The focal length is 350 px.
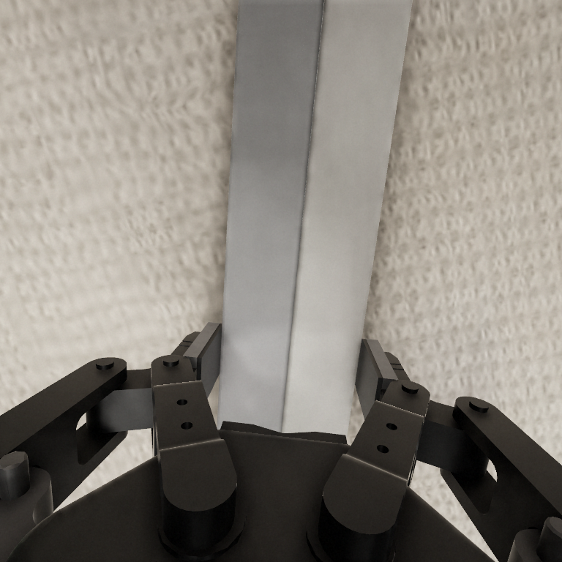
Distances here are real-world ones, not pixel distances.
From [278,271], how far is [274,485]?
83 millimetres

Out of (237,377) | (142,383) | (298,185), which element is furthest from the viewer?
(237,377)

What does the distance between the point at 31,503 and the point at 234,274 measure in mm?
91

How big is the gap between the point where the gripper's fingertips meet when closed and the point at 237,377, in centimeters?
2.5

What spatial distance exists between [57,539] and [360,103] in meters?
0.139

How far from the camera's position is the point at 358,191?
5.16 inches

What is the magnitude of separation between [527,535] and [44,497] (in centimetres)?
9.8

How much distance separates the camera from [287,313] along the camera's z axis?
0.473ft

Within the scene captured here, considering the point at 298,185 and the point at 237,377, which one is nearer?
the point at 298,185

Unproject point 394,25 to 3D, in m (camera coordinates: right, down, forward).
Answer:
(0.038, -0.085, 0.118)

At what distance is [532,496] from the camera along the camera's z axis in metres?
0.075

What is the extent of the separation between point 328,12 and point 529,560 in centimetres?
15.4

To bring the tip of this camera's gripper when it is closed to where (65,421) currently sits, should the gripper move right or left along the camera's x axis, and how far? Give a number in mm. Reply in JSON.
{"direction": "left", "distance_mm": 56}

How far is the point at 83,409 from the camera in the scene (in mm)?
91

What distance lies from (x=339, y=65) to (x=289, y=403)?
0.132 m

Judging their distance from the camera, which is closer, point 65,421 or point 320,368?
point 65,421

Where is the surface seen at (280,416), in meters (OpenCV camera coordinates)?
(0.000, 0.059, 0.156)

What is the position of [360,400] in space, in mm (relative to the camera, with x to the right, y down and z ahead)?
(32, 47, 141)

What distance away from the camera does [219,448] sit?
0.218ft

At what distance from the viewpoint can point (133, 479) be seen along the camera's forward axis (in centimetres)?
6.8

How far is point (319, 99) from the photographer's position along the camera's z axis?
0.409ft

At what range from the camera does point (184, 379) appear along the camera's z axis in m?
0.103

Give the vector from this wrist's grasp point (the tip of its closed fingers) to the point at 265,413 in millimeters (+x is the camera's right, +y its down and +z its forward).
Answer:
(-11, 27, 1)

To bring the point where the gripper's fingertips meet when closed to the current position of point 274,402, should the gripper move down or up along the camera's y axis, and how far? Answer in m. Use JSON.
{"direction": "down", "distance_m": 0.021}

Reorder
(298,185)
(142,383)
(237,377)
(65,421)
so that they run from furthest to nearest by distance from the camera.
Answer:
(237,377) → (298,185) → (142,383) → (65,421)

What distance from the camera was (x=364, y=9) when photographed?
0.117m
